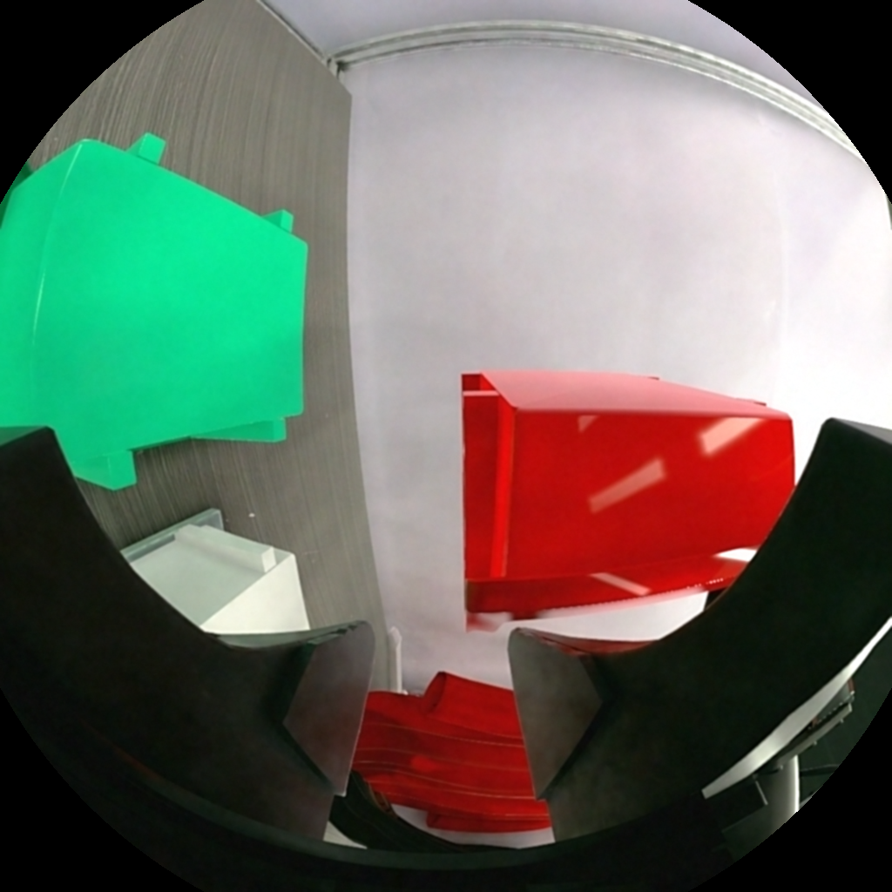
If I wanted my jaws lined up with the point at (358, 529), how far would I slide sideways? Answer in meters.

left: 0.113 m

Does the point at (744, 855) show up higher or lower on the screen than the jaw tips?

lower

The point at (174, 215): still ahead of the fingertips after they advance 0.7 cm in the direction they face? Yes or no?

yes

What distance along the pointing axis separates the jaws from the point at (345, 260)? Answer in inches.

12.8 in

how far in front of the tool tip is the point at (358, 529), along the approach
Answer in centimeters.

30.1 cm

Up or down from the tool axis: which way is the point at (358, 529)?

down

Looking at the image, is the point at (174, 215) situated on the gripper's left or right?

left

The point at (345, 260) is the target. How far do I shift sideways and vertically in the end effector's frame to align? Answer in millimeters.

left: 115 mm, up: 177 mm

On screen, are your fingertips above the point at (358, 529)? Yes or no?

no

